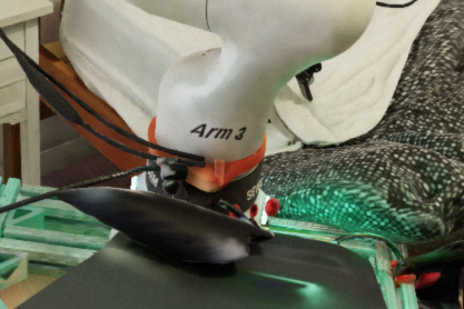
What's the black pointed shell's width?
around 0.048m
Longest visible extent of the black pointed shell?
around 0.166m
Estimate how far from the lens the black pointed shell is.
around 0.691m
